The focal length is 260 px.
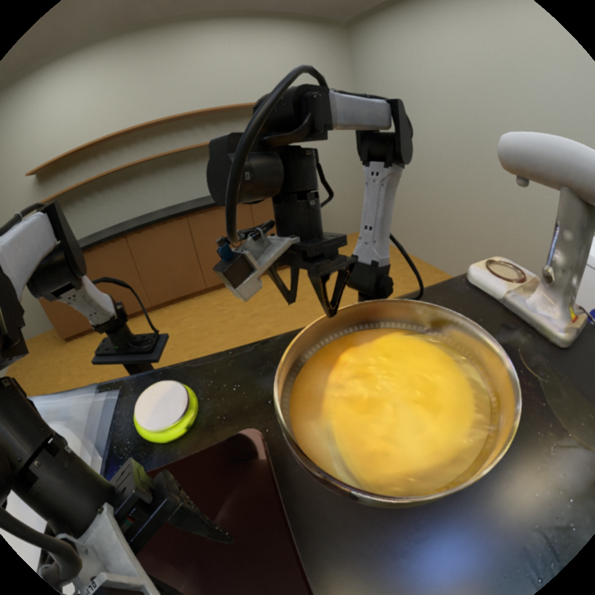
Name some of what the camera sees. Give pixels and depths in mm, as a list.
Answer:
- round metal container (350, 424): 284 mm
- white appliance (551, 165): 336 mm
- green white disc (156, 407): 395 mm

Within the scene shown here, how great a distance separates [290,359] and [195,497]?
22.9 cm

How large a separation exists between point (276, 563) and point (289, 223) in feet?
1.245

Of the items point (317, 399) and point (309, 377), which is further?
point (309, 377)

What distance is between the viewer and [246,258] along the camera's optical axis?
0.263 metres

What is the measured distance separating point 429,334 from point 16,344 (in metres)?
0.493

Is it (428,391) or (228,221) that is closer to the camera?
(228,221)

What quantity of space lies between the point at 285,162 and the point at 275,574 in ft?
1.453

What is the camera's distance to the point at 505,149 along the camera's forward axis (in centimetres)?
43.8

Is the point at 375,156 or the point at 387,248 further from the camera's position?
the point at 387,248

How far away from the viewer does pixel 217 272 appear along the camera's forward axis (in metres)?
0.261

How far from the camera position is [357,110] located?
0.972 ft

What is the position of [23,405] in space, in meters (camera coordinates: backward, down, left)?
(-0.086, 0.066, 0.167)

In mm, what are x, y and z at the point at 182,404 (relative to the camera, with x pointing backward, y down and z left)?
(-402, 186, 201)

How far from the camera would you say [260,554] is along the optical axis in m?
0.182

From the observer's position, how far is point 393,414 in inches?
11.22

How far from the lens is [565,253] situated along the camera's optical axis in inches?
15.25

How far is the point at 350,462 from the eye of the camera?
0.792 ft
